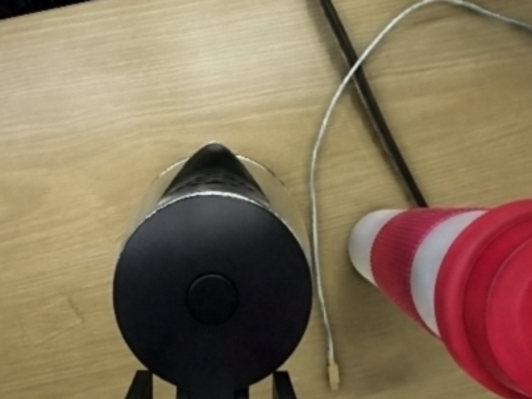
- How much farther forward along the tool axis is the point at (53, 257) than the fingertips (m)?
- 0.16 m.
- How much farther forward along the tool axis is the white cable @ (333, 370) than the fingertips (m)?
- 0.15 m.
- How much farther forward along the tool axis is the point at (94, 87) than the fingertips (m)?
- 0.16 m.
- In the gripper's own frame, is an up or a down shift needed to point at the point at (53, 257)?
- Up.
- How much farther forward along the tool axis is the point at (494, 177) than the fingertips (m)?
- 0.16 m.
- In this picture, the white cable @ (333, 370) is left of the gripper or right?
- Right.
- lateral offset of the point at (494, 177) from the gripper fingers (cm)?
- 26 cm to the right.
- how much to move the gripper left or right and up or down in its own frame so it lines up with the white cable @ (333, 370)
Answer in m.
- 0.11 m to the right / 0.07 m down.
